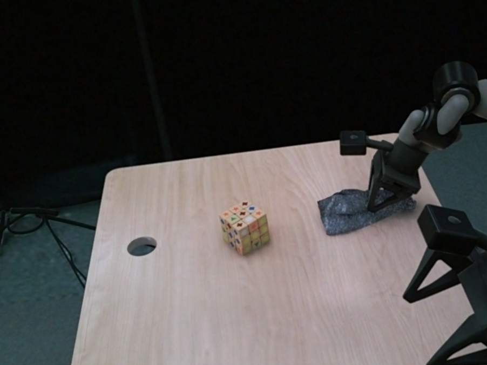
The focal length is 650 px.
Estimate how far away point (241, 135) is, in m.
2.515
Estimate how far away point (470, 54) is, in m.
2.401
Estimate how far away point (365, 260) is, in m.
1.017
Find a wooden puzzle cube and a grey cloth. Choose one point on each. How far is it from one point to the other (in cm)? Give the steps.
Wooden puzzle cube: at (237, 225), depth ~ 102.3 cm
Grey cloth: at (352, 207), depth ~ 107.3 cm
Difference in the image plane ~ 18.9 cm
Depth difference = 107.3 - 102.3 = 5.0 cm
Straight-line distance = sqrt(difference in the image plane**2 + depth difference**2) = sqrt(18.9**2 + 5.0**2) = 19.6 cm
